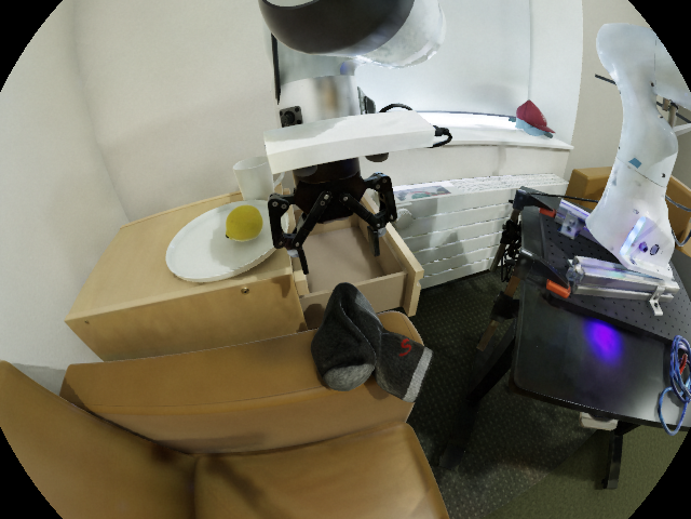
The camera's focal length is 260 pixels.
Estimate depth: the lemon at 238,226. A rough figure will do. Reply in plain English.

Roughly 44 cm.

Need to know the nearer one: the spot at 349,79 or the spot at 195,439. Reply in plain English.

The spot at 349,79 is closer.

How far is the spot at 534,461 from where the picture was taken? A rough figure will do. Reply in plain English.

Maybe 59 cm.

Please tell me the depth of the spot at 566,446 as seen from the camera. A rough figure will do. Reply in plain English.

Around 59 cm.

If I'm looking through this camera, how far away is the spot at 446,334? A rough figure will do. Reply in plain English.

The camera is 110 cm from the spot at 446,334.

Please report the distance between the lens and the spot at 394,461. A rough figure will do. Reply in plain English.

I'd say 39 cm.

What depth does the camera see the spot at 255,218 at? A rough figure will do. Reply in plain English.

Looks like 45 cm.

